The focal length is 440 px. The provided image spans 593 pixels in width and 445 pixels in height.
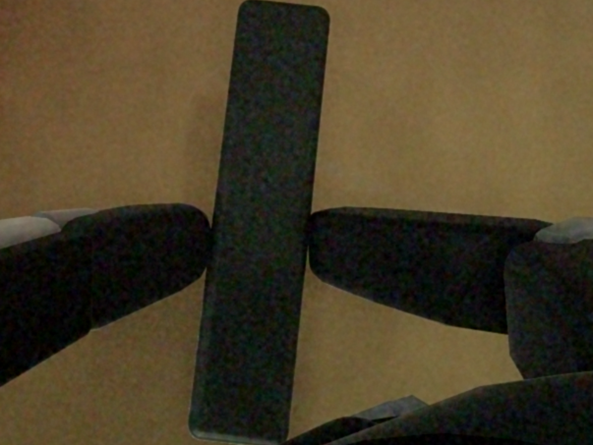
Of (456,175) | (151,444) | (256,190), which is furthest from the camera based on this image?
(456,175)

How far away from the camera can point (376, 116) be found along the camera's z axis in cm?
16.2

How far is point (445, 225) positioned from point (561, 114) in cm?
13.8

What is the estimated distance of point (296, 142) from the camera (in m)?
0.088

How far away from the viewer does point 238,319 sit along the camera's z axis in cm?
8.8

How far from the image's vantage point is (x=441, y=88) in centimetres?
16.7

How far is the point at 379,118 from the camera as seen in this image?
162mm

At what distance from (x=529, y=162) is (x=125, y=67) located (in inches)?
6.02

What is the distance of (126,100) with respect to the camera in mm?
150

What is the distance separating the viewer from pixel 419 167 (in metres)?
0.162

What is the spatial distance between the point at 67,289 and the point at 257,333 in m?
0.039

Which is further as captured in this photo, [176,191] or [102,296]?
[176,191]

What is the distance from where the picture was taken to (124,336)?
0.142 meters

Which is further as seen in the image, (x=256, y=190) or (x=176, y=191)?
(x=176, y=191)

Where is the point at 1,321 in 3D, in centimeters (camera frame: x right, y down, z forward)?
(-3.5, 1.1, 5.2)

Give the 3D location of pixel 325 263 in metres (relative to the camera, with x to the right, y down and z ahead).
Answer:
(0.005, 0.007, 0.087)

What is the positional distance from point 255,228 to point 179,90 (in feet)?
0.290
